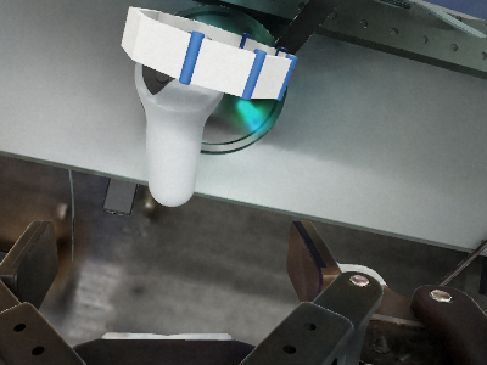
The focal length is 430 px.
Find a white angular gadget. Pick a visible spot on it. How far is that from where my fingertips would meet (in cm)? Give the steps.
Where the fingertips would meet: pixel (175, 225), depth ≈ 17.2 cm
White angular gadget: pixel (180, 79), depth ≈ 19.6 cm
Ahead = object depth − fingertip depth = 19.6 − 17.2 = 2.4 cm
Right of the fingertips ≈ 0.2 cm
Down from the fingertips ≈ -6.4 cm
Straight-line distance = √(ahead² + right² + down²) = √(2.4² + 0.2² + (-6.4)²) = 6.8 cm
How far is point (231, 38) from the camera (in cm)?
26.4
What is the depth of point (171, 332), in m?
1.043
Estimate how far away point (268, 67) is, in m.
0.204
